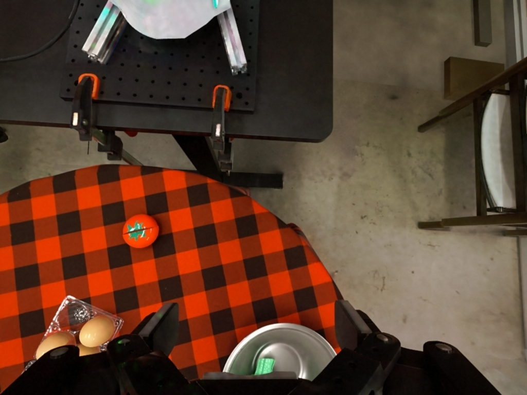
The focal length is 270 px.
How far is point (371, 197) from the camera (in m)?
1.34
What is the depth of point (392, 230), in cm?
132.3
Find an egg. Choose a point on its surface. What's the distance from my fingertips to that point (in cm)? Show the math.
Where the fingertips would meet: at (256, 309), depth ≈ 16.4 cm
Egg: at (90, 335), depth ≈ 42.4 cm
Ahead = object depth - fingertip depth = 42.4 - 16.4 = 26.0 cm
Right of the fingertips ≈ -26.3 cm
Down from the fingertips ≈ 14.6 cm
Straight-line distance = sqrt(ahead^2 + right^2 + down^2) = sqrt(26.0^2 + (-26.3)^2 + 14.6^2) = 39.8 cm
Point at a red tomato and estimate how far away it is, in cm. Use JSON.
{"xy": [136, 221], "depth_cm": 47.5}
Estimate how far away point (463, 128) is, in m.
1.43
